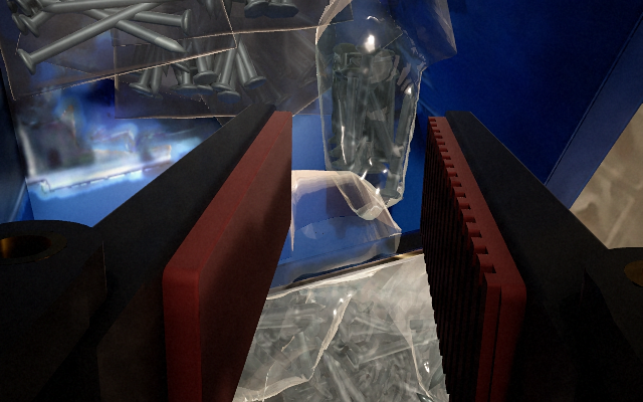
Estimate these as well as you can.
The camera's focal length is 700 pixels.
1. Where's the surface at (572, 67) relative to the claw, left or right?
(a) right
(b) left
(a) right
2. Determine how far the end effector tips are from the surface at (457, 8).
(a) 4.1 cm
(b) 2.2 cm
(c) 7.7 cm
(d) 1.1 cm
(c) 7.7 cm
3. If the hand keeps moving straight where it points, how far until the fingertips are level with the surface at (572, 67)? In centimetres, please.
1.6 cm
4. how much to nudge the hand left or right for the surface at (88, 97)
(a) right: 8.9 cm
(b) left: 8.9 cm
(b) left: 8.9 cm
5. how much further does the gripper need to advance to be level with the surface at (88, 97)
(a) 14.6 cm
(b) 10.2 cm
(b) 10.2 cm
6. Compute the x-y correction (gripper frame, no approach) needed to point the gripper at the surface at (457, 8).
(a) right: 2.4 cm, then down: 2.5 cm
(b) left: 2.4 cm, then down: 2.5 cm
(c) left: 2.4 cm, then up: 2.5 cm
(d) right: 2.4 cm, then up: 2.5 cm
(d) right: 2.4 cm, then up: 2.5 cm
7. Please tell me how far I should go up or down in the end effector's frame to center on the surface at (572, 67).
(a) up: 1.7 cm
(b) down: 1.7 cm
(a) up: 1.7 cm
